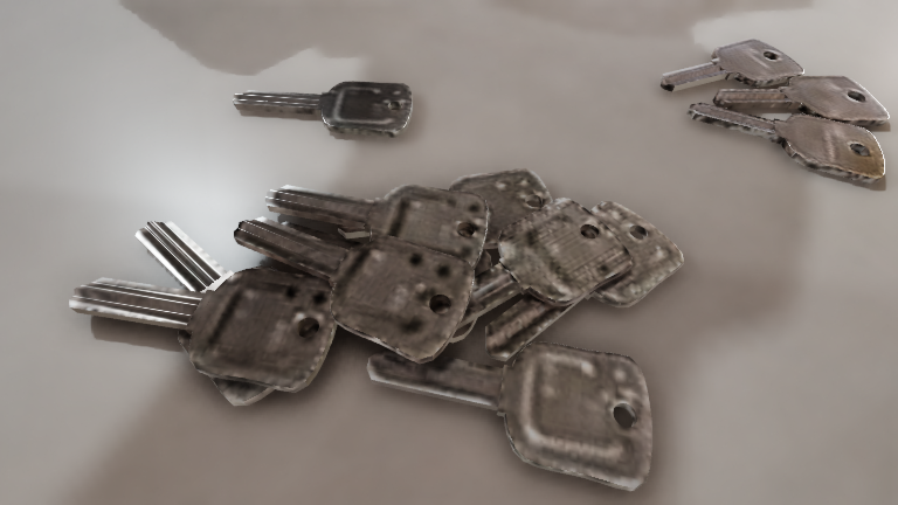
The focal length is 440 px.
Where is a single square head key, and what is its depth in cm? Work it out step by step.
Position in the image: (336, 104)
Edge pixels: (232, 102), (411, 111)
Size in the image = sqrt((411 - 232)^2 + (111 - 102)^2) = 179 px
True size: about 4.6 cm
Depth = focal length * true size / size in the image = 440 * 4.6 / 179 = 11.3 cm
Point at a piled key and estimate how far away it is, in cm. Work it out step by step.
Position in the image: (263, 310)
Edge pixels: (73, 295), (333, 338)
Size in the image = sqrt((333 - 73)^2 + (338 - 295)^2) = 264 px
True size: about 4.7 cm
Depth = focal length * true size / size in the image = 440 * 4.7 / 264 = 7.8 cm
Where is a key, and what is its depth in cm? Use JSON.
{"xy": [841, 138], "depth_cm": 11.2}
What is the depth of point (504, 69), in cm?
13.0
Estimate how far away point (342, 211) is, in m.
0.090
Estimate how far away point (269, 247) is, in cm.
8.1
